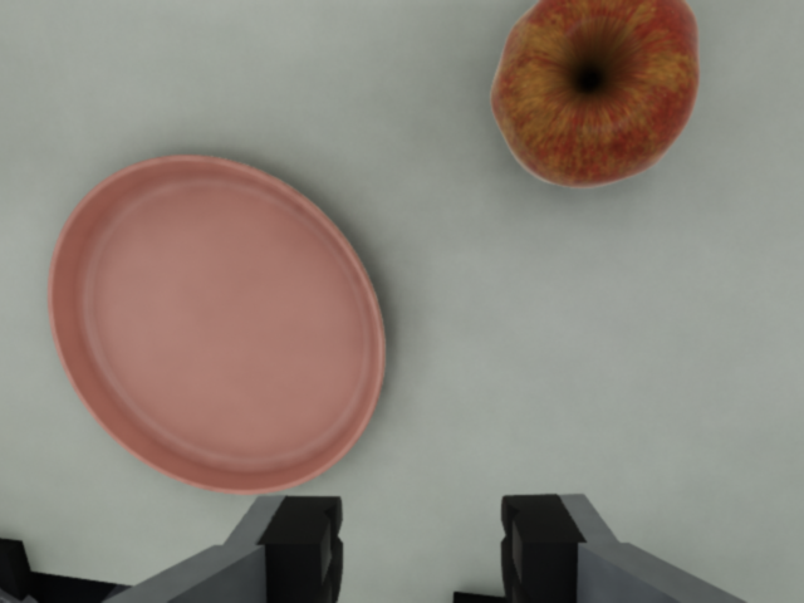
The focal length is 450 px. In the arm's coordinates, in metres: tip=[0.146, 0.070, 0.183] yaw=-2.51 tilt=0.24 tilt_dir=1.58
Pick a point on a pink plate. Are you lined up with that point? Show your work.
Pink plate: at (165, 318)
Spot straight below the gripper: (464, 298)
Gap right in the image ≈ -0.179 m
Gap up in the image ≈ -0.016 m
Image right, in the arm's axes = (cos(yaw), sin(yaw)) = (cos(-2.51), sin(-2.51)) = (-0.807, -0.590)
Image up, in the arm's axes = (-sin(yaw), cos(yaw)) = (0.590, -0.807)
Move = gap right * image right + gap up * image up = -0.179 * (-0.807, -0.590) + (-0.016) * (0.590, -0.807) = (0.135, 0.119) m
Target = tip + move = (0.146, 0.070) + (0.135, 0.119) = (0.281, 0.189) m
Length of the move = sqrt(0.135^2 + 0.119^2) = 0.180 m
Lined up (within 0.02 m)? 0.180 >= 0.02, so no
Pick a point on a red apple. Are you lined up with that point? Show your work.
Red apple: at (572, 98)
Spot straight below the gripper: (464, 298)
Gap right in the image ≈ 0.039 m
Gap up in the image ≈ 0.090 m
Image right, in the arm's axes = (cos(yaw), sin(yaw)) = (cos(-2.51), sin(-2.51)) = (-0.807, -0.590)
Image up, in the arm's axes = (-sin(yaw), cos(yaw)) = (0.590, -0.807)
Move = gap right * image right + gap up * image up = 0.039 * (-0.807, -0.590) + 0.090 * (0.590, -0.807) = (0.022, -0.096) m
Target = tip + move = (0.146, 0.070) + (0.022, -0.096) = (0.168, -0.026) m
Length of the move = sqrt(0.022^2 + (-0.096)^2) = 0.098 m
Lined up (within 0.02 m)? 0.098 >= 0.02, so no
